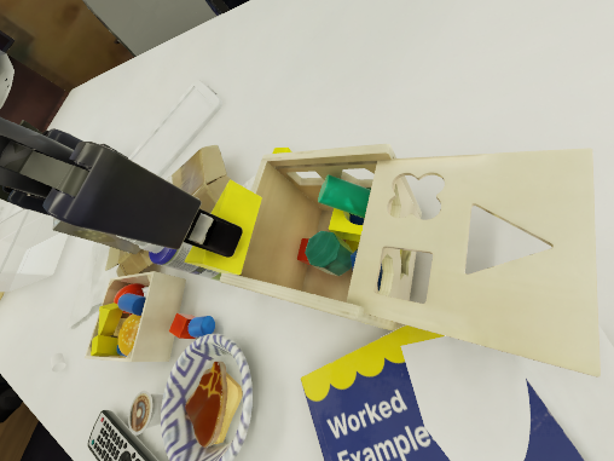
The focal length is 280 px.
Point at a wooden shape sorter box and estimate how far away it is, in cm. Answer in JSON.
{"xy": [479, 306], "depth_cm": 16.7}
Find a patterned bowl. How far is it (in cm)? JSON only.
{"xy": [190, 370], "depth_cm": 39.4}
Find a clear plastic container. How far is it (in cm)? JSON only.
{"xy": [3, 246], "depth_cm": 94.0}
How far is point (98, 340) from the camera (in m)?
0.462
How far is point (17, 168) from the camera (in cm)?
9.9
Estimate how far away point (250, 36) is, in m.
0.755
